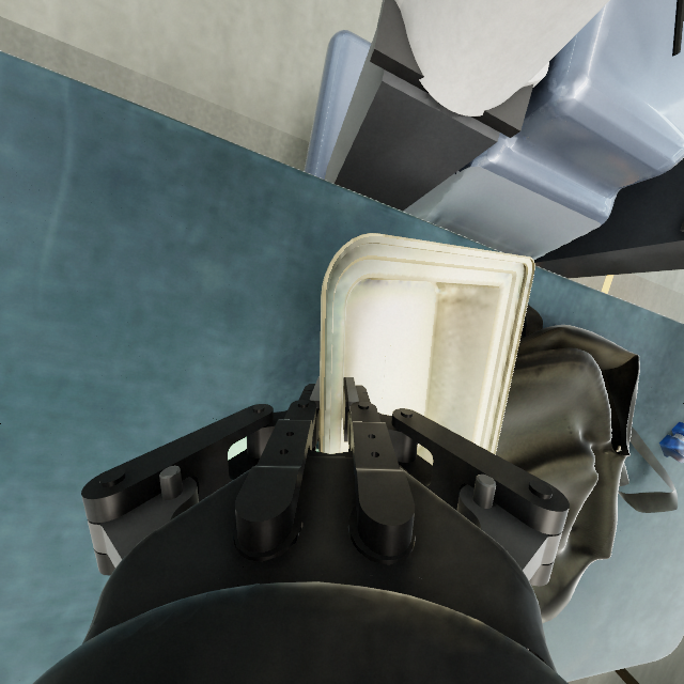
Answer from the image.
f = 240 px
Question: Which object has the greater depth, point (x=527, y=455) or point (x=651, y=319)?
A) point (x=651, y=319)
B) point (x=527, y=455)
Answer: A) point (x=651, y=319)

Question: whats closer to the camera point (x=210, y=386) or point (x=306, y=62)
A) point (x=210, y=386)
B) point (x=306, y=62)
Answer: A) point (x=210, y=386)

Question: Can you see whether point (x=280, y=616) or point (x=144, y=112) is farther from the camera?
A) point (x=144, y=112)
B) point (x=280, y=616)
Answer: A) point (x=144, y=112)

Question: What's the distance to point (x=466, y=35) from the camera position?
A) 4 inches
B) 8 inches
Answer: B) 8 inches

